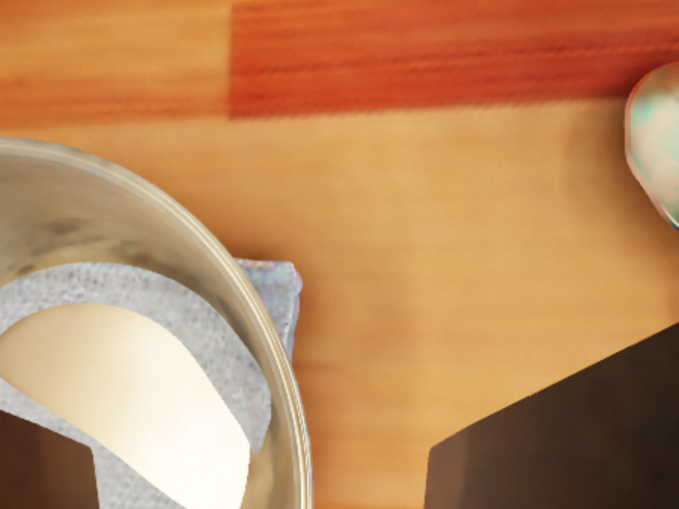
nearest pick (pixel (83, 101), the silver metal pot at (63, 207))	The silver metal pot at (63, 207).
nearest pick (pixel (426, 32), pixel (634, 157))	Pixel (634, 157).
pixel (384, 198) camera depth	15.7cm.
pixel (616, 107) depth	15.3cm.
